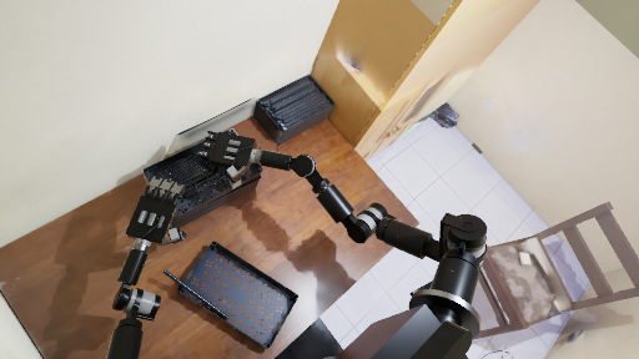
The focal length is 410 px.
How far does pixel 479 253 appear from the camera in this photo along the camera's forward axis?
3.552ft

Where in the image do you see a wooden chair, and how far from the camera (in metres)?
(541, 283), 2.143 metres

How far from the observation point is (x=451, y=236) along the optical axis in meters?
1.077

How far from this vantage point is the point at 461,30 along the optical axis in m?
1.402

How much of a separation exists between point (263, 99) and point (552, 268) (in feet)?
5.764

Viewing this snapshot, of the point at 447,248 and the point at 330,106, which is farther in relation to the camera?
the point at 330,106

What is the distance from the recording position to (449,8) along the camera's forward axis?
1.173 m

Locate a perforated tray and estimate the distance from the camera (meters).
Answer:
(212,248), 1.427 meters

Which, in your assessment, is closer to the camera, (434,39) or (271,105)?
(434,39)

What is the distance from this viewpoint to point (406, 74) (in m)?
1.405

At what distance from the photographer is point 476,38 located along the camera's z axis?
1685mm

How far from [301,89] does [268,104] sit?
0.558 ft

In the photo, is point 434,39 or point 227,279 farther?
point 227,279

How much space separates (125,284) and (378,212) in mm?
761

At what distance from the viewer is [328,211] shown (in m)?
1.282

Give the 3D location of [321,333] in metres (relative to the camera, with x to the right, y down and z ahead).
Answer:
(0.008, 0.662, 1.782)

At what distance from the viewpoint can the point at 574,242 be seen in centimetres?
209.1

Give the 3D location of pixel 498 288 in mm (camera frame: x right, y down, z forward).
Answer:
(915, 558, 2120)

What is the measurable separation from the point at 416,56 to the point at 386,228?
1.848 feet

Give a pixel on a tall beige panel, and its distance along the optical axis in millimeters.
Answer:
(464, 40), 1574 millimeters
